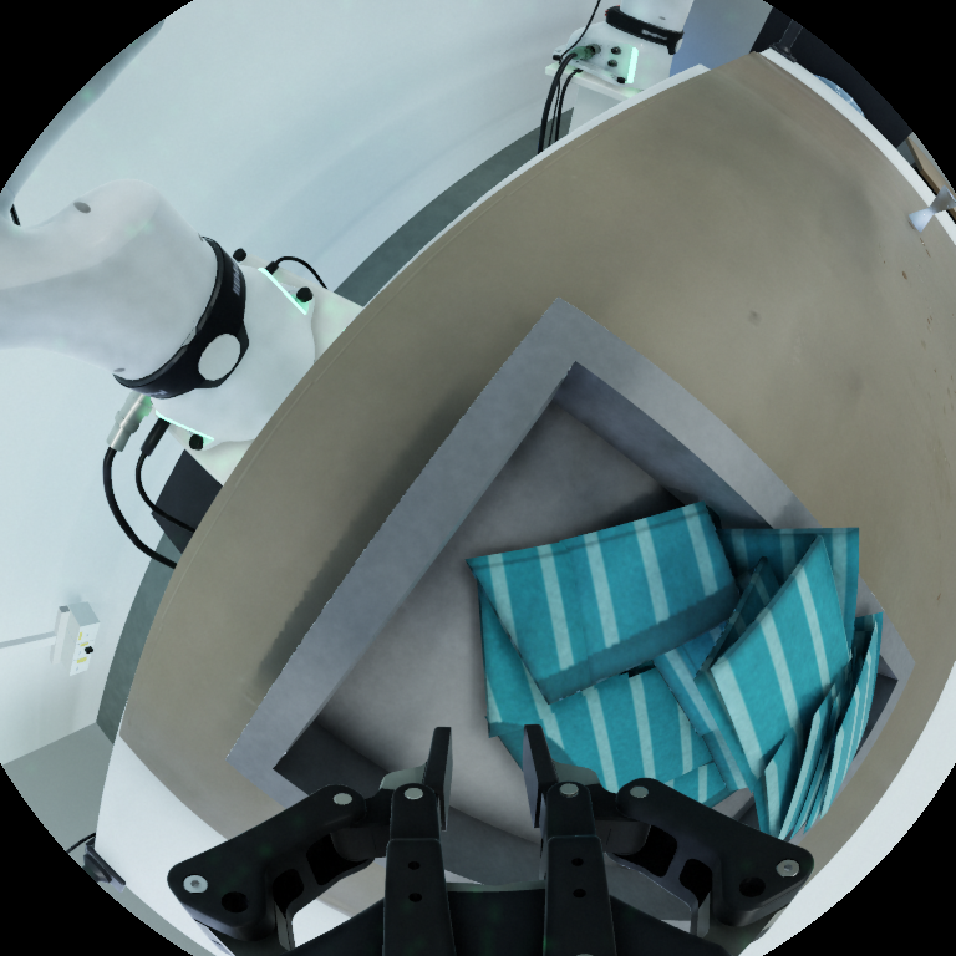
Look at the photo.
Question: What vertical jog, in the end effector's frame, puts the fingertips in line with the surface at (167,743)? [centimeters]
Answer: down 10.7 centimeters

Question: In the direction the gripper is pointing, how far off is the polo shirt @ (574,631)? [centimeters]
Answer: approximately 4.9 centimeters

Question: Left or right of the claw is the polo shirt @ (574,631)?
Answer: right

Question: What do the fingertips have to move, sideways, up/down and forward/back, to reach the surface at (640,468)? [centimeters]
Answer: right 8.5 centimeters, up 11.3 centimeters, forward 6.8 centimeters

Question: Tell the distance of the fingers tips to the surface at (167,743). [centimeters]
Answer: approximately 28.5 centimeters

